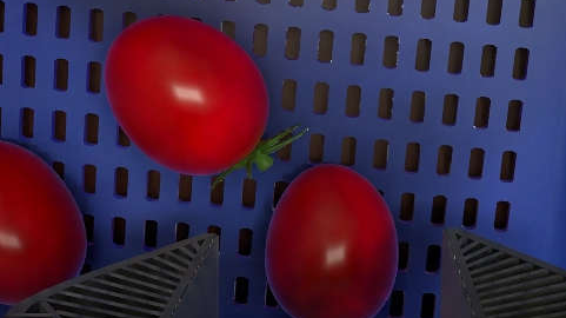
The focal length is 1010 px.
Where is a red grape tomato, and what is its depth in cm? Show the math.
Pixel: (157, 63)
Edge pixels: (123, 30), (262, 170)
Size in pixels = √((262 − 123)² + (170 − 30)²) = 197 px
Physical size ≈ 4.2 cm
Distance = focal length × physical size ÷ size in pixels = 1010 × 4.2 ÷ 197 = 21.5 cm
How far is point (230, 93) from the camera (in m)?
0.204
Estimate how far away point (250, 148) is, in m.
0.214
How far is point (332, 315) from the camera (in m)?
0.211
